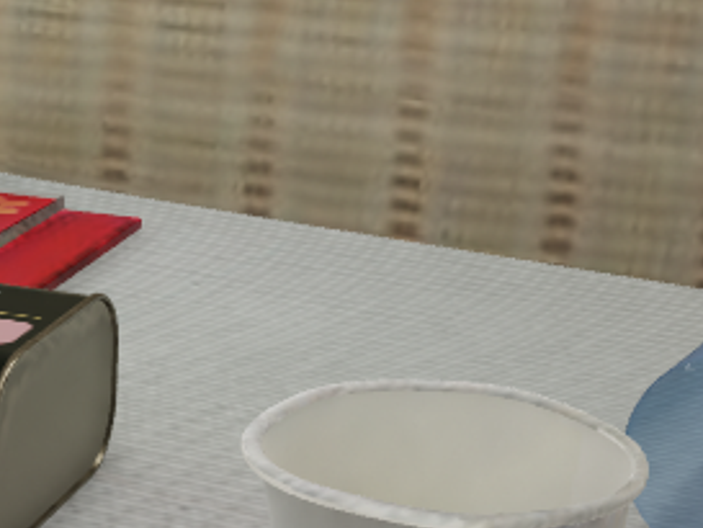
Of the surface at (238, 37) and the surface at (196, 454), which lies nearer to the camera? Answer: the surface at (196, 454)
What's the depth to the surface at (449, 81)? Answer: about 93.0 centimeters
What's the z-distance of the surface at (441, 431) from the camera? Answer: about 46.7 centimeters
How far into the scene is the surface at (356, 73), counting from the camera? Answer: about 93.7 centimeters
I want to know how far the surface at (263, 526) is from the camera. Answer: about 59.2 centimeters
